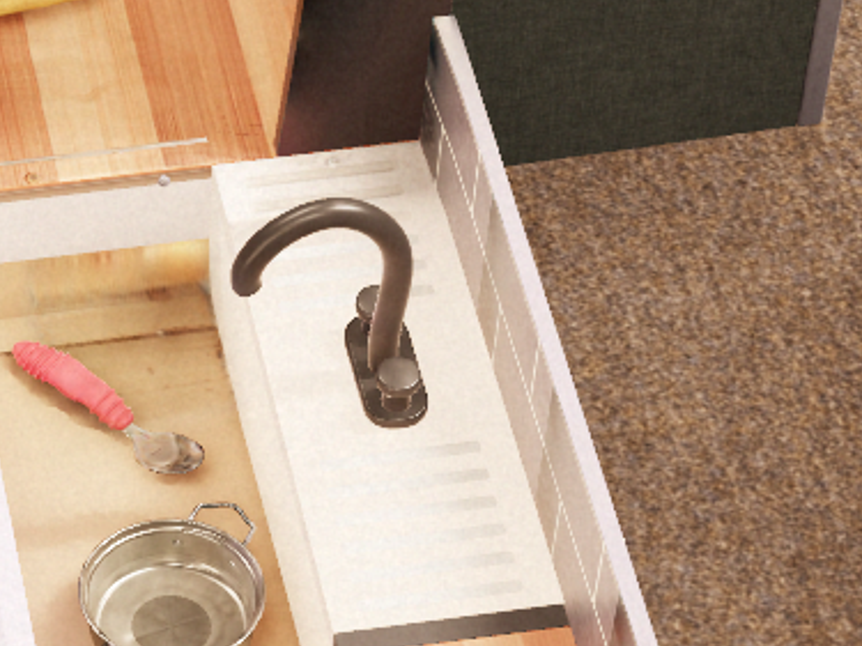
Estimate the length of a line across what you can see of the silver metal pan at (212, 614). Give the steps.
Actual size ≈ 9.9 cm
Edge pixels: (78, 600), (263, 576)
Size in pixels = √((263 − 78)² + (600 − 576)²) = 187 px
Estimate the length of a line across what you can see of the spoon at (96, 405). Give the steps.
Actual size ≈ 12.8 cm
Edge pixels: (11, 347), (192, 470)
Size in pixels = √((192 − 11)² + (470 − 347)²) = 219 px
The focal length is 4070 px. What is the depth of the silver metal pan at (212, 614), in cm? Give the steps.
Distance = focal length × actual size / size in pixels = 4070 × 9.9 / 187 = 215.5 cm
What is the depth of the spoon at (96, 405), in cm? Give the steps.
Distance = focal length × actual size / size in pixels = 4070 × 12.8 / 219 = 237.9 cm
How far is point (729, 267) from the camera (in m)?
2.89
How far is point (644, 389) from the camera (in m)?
2.82
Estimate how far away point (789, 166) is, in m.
2.96
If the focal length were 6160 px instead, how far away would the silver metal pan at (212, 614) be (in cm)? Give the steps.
Distance = focal length × actual size / size in pixels = 6160 × 9.9 / 187 = 326.1 cm
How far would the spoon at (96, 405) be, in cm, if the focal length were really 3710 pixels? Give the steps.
Distance = focal length × actual size / size in pixels = 3710 × 12.8 / 219 = 216.8 cm
